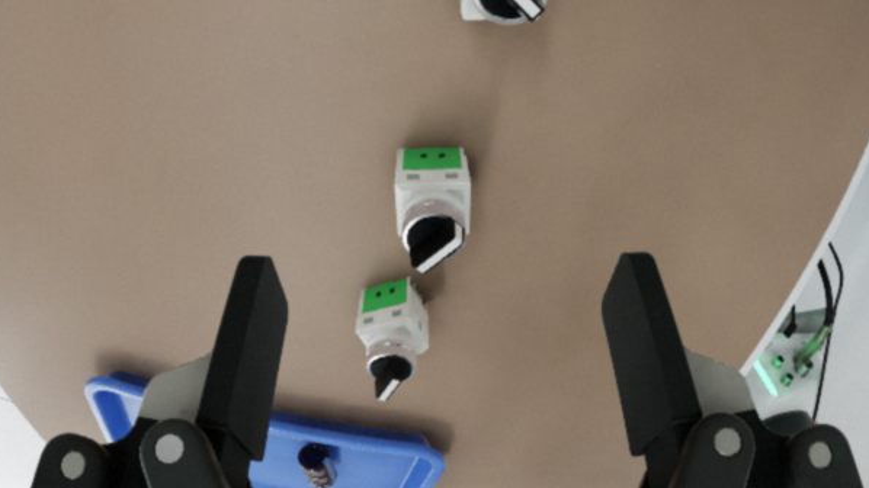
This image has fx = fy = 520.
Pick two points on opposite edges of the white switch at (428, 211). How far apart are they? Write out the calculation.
Real size ≈ 3.4 cm
Edges: (396, 211), (469, 211)
Size in the image = 469 − 396 = 73 px
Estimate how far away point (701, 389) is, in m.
0.077
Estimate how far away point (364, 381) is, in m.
0.376
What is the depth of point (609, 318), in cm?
10.7
